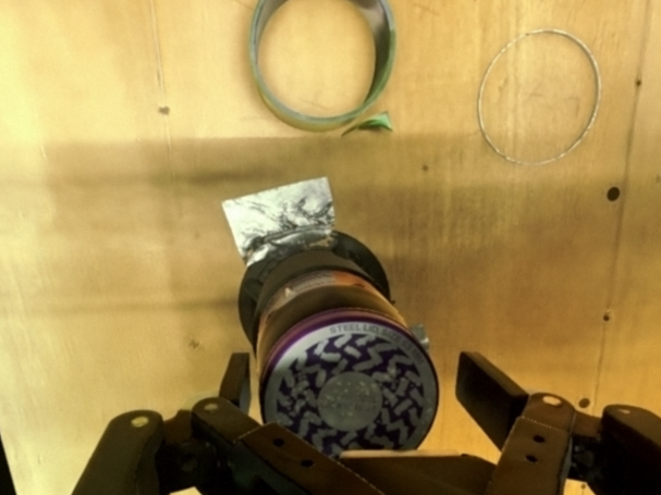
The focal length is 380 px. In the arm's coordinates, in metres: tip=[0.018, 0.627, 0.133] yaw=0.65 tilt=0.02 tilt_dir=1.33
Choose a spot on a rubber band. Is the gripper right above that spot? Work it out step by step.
Rubber band: at (478, 114)
Going straight down, the gripper lands at: (321, 304)
Error right in the picture ≈ 0.099 m
Error up in the picture ≈ 0.123 m
Picture right, in the arm's axes = (cos(yaw), sin(yaw)) = (cos(0.65), sin(0.65)) = (0.796, 0.605)
Picture up, in the arm's axes = (-sin(yaw), cos(yaw)) = (-0.605, 0.796)
Move = error right × picture right + error up × picture up = 0.099 × (0.796, 0.605) + 0.123 × (-0.605, 0.796) = (0.004, 0.158) m
Goal = tip + move = (0.018, 0.627) + (0.004, 0.158) = (0.022, 0.785) m
Distance to move = √(0.004² + 0.158²) = 0.158 m
Lined up (within 0.02 m)? 0.158 ≥ 0.02, so no
